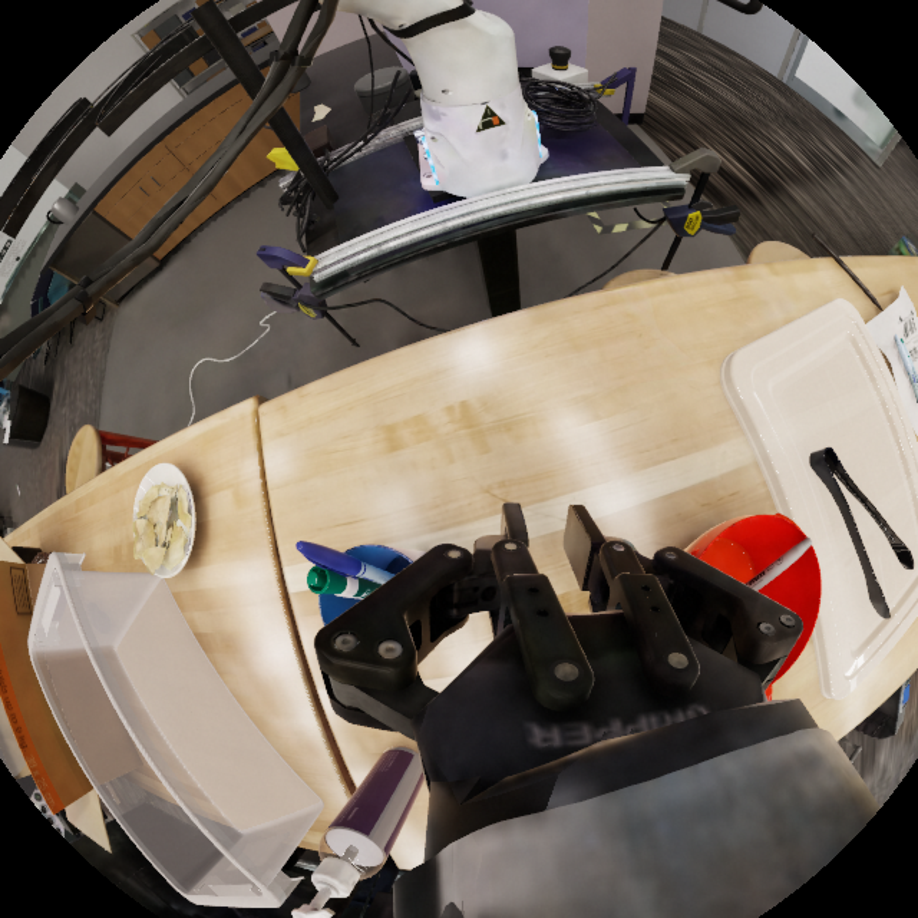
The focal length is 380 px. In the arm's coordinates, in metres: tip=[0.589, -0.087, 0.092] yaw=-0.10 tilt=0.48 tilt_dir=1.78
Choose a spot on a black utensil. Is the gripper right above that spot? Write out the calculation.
Black utensil: pixel (826, 458)
Where the gripper would land: (533, 521)
Offset right in the image ≈ 0.299 m
Offset up in the image ≈ 0.057 m
Image right, in the arm's axes = (cos(yaw), sin(yaw)) = (cos(-0.10), sin(-0.10)) = (0.995, -0.100)
Image up, in the arm's axes = (-sin(yaw), cos(yaw)) = (0.100, 0.995)
Move = offset right × image right + offset up × image up = 0.299 × (0.995, -0.100) + 0.057 × (0.100, 0.995) = (0.303, 0.027) m
Target = tip + move = (0.589, -0.087) + (0.303, 0.027) = (0.892, -0.060) m
Length of the move = √(0.303² + 0.027²) = 0.304 m
Lined up (within 0.02 m)? 0.304 ≥ 0.02, so no
